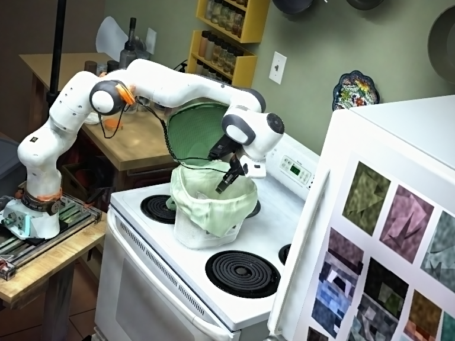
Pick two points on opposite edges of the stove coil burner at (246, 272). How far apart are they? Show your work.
Physical span ≈ 20.6 cm
Edges: (214, 261), (275, 282)
Span in pixels = √((275 − 214)² + (282 − 261)²) = 65 px
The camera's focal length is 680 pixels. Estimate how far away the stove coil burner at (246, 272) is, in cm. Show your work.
Distance = focal length × physical span ÷ span in pixels = 680 × 20.6 ÷ 65 = 215.5 cm
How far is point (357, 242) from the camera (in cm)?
136.8
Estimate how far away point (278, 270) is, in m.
2.209
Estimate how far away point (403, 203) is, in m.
1.263
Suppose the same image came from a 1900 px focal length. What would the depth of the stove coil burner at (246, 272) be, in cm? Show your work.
Distance = focal length × physical span ÷ span in pixels = 1900 × 20.6 ÷ 65 = 602.2 cm
